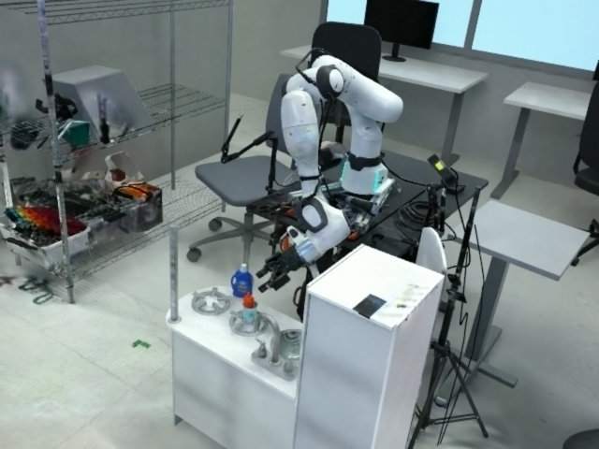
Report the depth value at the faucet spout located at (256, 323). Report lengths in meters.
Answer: 1.7 meters
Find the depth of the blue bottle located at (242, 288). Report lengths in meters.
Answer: 2.0 meters
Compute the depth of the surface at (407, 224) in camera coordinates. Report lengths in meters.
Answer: 2.1 meters
